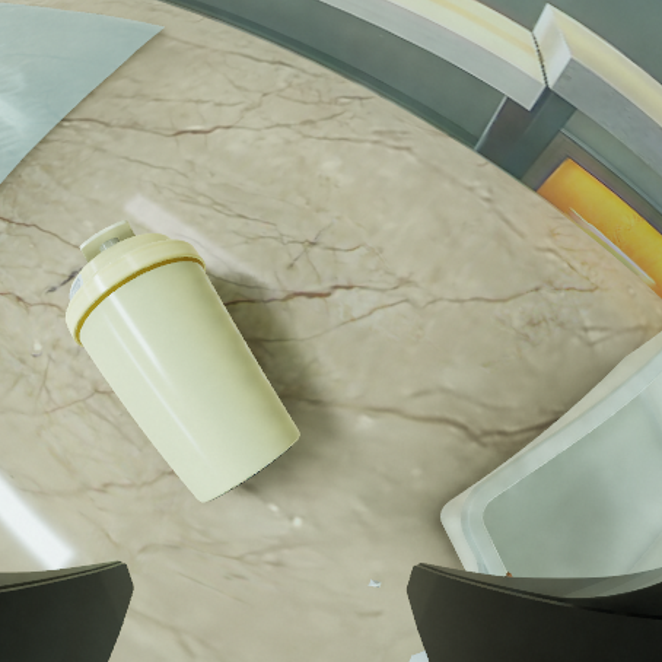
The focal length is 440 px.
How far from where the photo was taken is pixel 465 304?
0.33 metres

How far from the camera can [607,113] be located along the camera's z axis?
26.5 centimetres

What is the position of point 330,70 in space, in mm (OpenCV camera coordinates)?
(6, -276, 406)

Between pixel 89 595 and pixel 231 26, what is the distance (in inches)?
21.32

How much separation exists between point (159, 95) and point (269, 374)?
29.0 centimetres

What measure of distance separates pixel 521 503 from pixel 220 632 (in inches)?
8.54

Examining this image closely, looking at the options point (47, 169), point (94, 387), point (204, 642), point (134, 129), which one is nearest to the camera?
point (204, 642)

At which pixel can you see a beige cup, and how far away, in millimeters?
[191,378], 197 millimeters

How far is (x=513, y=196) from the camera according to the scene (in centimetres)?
38.0

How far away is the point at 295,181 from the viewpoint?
1.115 feet

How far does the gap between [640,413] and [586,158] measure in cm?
22.9

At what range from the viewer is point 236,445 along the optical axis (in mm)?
197

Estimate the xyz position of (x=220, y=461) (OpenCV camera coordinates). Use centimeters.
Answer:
(-5.0, 6.2, 19.5)

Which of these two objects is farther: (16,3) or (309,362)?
(16,3)

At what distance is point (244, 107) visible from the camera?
361 millimetres

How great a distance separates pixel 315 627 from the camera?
23.2 cm

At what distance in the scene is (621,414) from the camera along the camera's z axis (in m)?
0.32

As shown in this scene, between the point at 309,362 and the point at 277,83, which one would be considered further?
the point at 277,83
